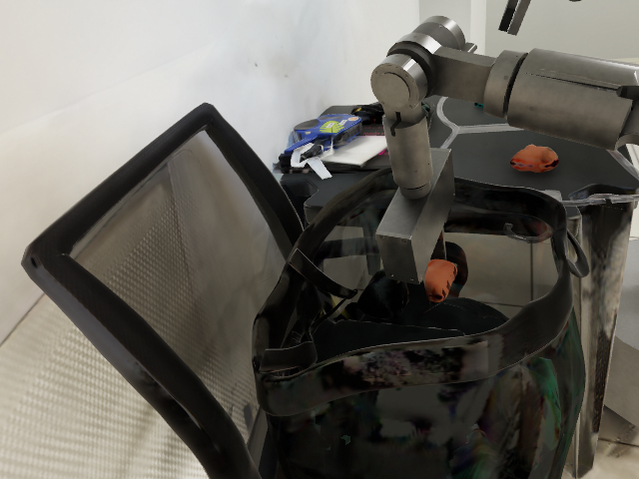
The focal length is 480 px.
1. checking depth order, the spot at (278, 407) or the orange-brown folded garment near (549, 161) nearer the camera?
the spot at (278, 407)
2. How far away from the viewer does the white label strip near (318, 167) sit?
around 103.0 cm
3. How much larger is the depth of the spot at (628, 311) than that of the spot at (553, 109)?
around 70.4 cm
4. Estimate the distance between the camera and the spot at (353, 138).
around 114.1 cm
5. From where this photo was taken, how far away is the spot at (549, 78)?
around 40.5 cm
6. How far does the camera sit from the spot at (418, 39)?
around 47.8 cm
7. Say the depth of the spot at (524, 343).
around 43.0 cm
